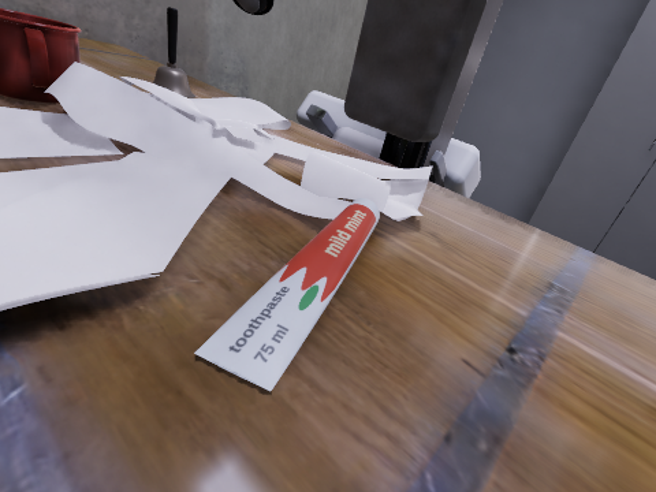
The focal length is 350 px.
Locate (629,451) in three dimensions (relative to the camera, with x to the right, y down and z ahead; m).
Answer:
(0.134, 0.091, 0.149)

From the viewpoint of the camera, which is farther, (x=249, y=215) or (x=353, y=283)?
(x=249, y=215)

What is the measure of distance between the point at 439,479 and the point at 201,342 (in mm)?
107

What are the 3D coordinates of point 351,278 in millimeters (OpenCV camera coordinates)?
(16, 21, 224)

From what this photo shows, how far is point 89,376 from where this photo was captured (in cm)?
12.9

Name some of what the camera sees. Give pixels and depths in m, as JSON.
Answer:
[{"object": "white paper", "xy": [25, 248], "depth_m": 0.153}, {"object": "red cup", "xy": [10, 43], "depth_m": 0.355}, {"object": "silver bell", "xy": [179, 84], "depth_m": 0.585}, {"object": "toothpaste tube", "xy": [330, 258], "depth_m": 0.208}]

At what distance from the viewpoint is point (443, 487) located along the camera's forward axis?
120 mm

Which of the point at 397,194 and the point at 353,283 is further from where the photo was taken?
the point at 397,194

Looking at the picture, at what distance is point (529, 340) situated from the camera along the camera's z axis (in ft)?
0.674

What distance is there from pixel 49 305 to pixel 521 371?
22.7 cm

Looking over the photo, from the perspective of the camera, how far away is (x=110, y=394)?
12.5cm

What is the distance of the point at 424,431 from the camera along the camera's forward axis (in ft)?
0.451

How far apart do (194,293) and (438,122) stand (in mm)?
517

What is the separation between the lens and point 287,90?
1.556m

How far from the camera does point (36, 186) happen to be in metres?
0.229

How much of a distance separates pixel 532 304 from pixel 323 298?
163 mm

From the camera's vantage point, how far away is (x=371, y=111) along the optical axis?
23.11 inches

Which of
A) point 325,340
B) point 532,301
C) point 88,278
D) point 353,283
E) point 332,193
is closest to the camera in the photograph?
point 88,278
